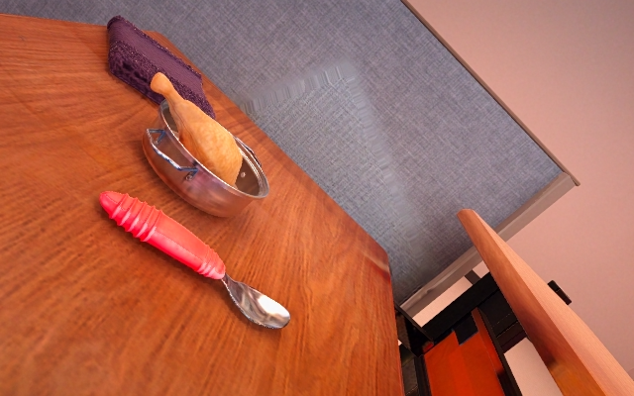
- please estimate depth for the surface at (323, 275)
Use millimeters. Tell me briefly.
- It's 440mm away.
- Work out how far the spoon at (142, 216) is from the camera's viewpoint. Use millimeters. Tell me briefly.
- Roughly 270mm from the viewpoint.
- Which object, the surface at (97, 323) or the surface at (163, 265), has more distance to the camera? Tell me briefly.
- Farther: the surface at (163, 265)
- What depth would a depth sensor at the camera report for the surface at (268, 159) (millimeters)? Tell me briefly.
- Roughly 568mm.
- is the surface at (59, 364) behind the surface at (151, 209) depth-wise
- No
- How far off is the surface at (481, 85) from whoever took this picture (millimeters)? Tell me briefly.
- The depth is 611mm.
